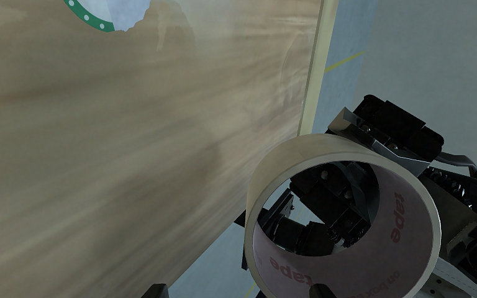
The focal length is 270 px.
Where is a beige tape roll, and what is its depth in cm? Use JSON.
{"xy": [408, 249], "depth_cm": 12.7}
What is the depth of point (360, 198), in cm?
16.5
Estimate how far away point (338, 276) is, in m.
0.149
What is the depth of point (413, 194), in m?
0.113
